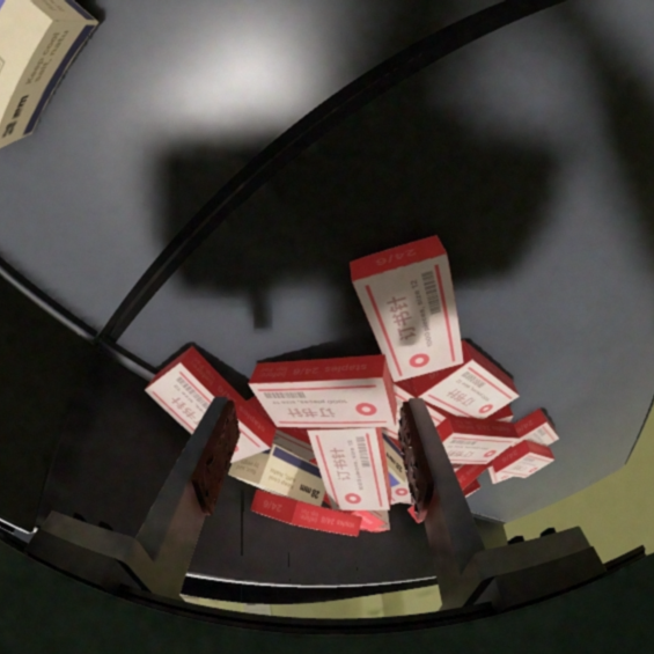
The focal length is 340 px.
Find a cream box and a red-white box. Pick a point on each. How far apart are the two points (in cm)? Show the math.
Cream box: at (31, 105), depth ≈ 6.1 cm
Red-white box: at (350, 456), depth ≈ 17.9 cm
Gap in the image plane ≈ 18.6 cm
Depth gap = 17.9 - 6.1 = 11.8 cm
Total distance = √(gap in the image plane² + depth gap²) = √(18.6² + 11.8²) = 22.0 cm
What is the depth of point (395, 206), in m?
0.120
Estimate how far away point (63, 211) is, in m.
0.102
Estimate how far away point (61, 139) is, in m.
0.082
